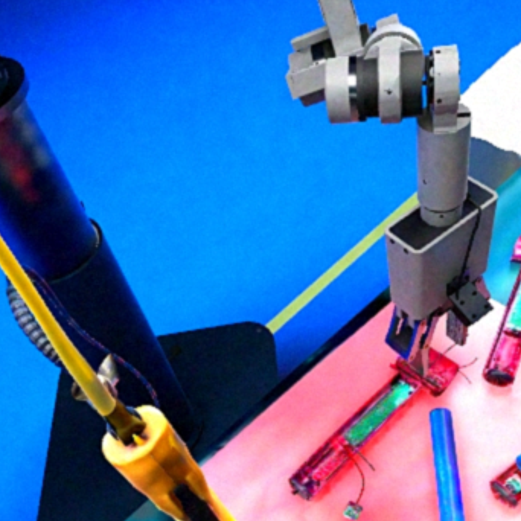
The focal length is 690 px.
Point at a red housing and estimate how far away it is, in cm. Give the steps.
Location: (348, 448)
Opposite edges: (310, 501), (445, 356)
Apparent span = sqrt((445 - 310)^2 + (501 - 356)^2) = 198 px
Real span ≈ 23.5 cm
Depth = focal length * real span / apparent span = 690 * 23.5 / 198 = 81.9 cm
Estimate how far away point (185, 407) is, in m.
1.423
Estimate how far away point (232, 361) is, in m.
1.582
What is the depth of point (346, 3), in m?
0.706
